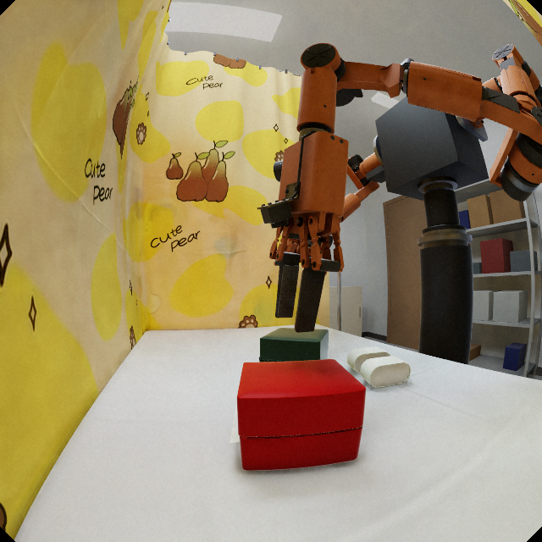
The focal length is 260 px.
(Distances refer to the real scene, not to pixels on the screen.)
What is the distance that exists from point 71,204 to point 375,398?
488 millimetres

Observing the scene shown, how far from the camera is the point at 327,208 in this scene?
0.759 feet

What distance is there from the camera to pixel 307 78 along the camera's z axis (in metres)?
0.238

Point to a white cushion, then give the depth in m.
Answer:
(380, 367), 0.347 m

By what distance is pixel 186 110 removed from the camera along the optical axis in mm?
888

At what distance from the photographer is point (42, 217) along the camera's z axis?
7.03 inches

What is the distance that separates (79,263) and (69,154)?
15.0 cm

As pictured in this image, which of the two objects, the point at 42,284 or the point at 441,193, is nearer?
the point at 42,284

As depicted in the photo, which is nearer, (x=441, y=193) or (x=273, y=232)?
(x=441, y=193)

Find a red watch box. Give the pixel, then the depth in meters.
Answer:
[330,402], 0.182 meters

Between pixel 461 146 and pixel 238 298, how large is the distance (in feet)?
2.832

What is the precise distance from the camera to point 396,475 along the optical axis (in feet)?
0.492

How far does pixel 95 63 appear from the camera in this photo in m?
0.217

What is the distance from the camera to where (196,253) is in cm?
88.1

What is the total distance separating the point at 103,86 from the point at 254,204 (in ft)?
2.484

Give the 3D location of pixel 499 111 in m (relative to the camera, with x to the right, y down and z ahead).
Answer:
(0.261, -0.183, 0.169)

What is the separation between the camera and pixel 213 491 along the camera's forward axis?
14.6 centimetres

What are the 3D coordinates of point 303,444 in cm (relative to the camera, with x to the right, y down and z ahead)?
(2.7, 14.3, 17.8)

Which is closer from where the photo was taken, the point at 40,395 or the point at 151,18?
the point at 40,395
